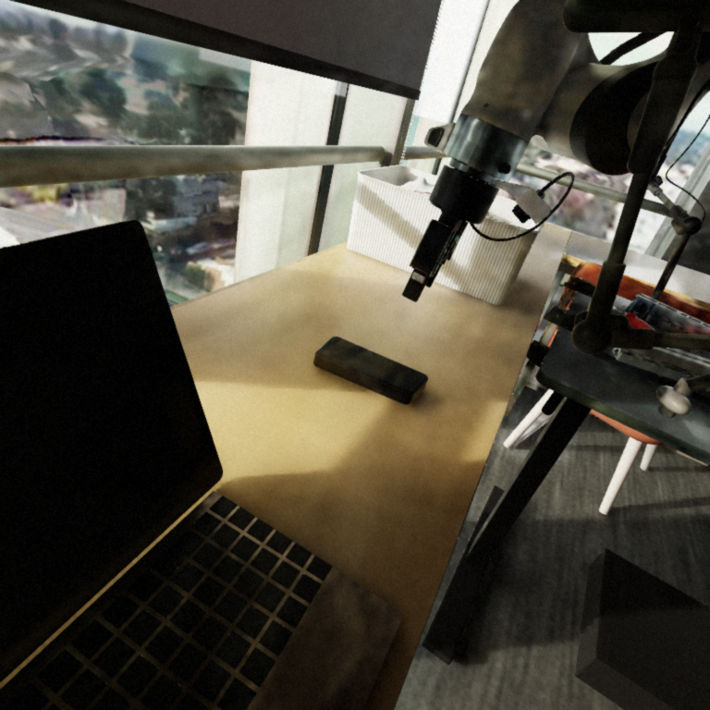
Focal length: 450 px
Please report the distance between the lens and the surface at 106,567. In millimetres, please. 294
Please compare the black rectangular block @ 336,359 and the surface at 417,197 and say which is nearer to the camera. black rectangular block @ 336,359
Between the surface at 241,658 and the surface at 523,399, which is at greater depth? surface at 523,399
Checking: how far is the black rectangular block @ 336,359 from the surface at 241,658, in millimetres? 344
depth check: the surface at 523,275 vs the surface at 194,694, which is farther surface at 523,275
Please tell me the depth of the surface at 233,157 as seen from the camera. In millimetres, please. 692
